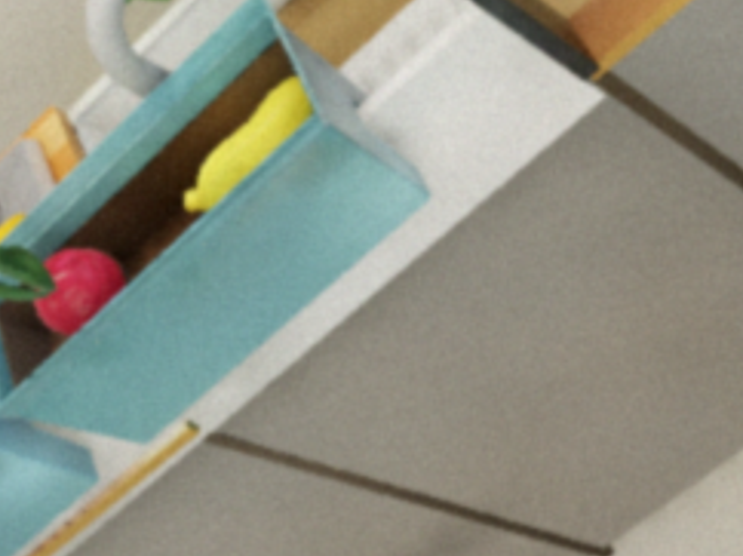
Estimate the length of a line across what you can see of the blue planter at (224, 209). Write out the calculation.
Actual size ≈ 25.9 cm
Opposite edges: (10, 417), (354, 83)
Size in pixels = sqrt((354 - 10)^2 + (417 - 83)^2) = 479 px
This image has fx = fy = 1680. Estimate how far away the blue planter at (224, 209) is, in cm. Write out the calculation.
Distance from the camera = focal length * actual size / size in pixels = 1680 * 25.9 / 479 = 90.8 cm
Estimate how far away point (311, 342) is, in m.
1.033
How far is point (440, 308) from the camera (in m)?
1.058
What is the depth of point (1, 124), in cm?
217.9
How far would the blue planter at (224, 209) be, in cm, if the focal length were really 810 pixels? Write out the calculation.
Distance from the camera = focal length * actual size / size in pixels = 810 * 25.9 / 479 = 43.8 cm
